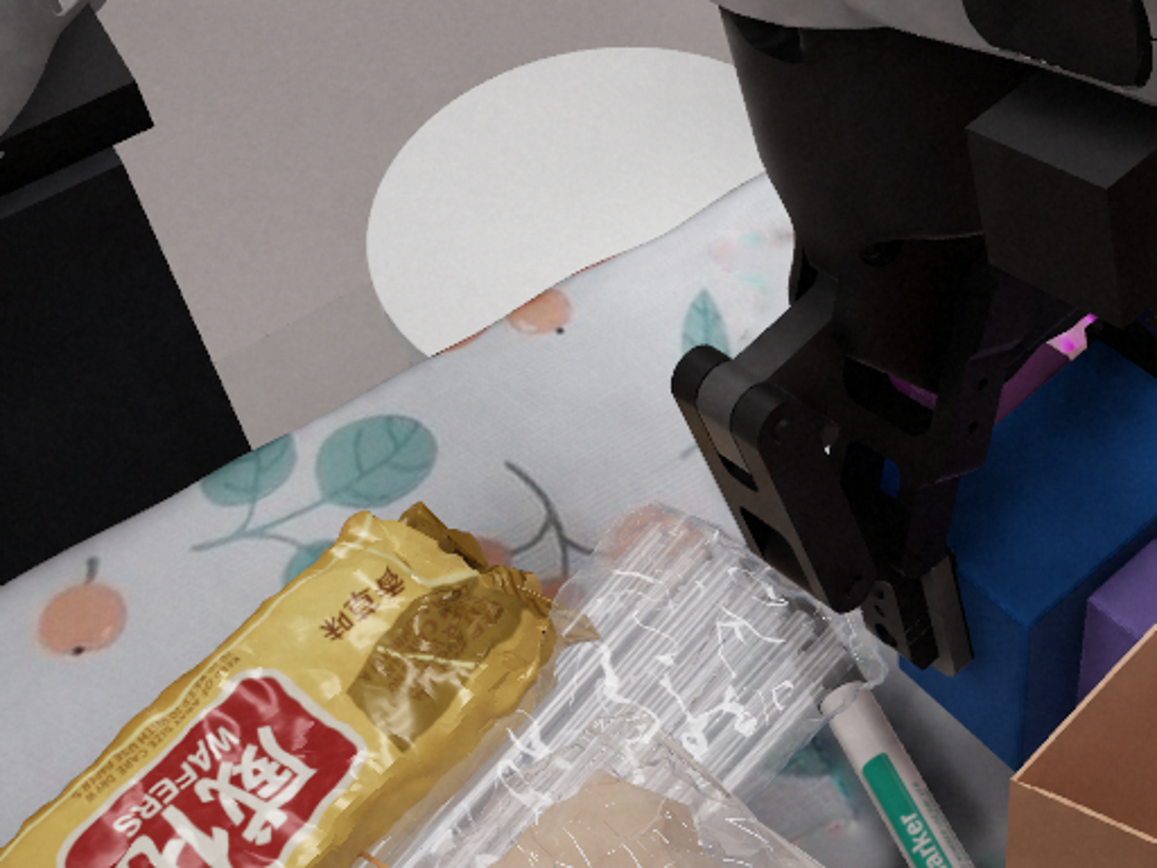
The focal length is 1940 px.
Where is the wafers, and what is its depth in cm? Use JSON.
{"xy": [227, 778], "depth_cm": 44.1}
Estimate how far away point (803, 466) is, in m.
0.345
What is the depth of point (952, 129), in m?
0.306
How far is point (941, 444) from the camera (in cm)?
36.2
